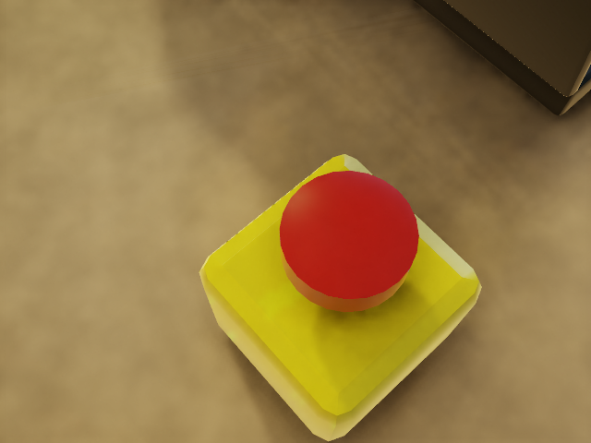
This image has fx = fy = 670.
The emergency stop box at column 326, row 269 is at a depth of 18 cm.
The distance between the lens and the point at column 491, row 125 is 30 cm.
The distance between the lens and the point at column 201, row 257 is 28 cm.
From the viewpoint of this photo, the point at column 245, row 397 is 26 cm away.
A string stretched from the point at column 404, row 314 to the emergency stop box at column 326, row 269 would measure 4 cm.
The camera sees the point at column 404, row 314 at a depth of 21 cm.
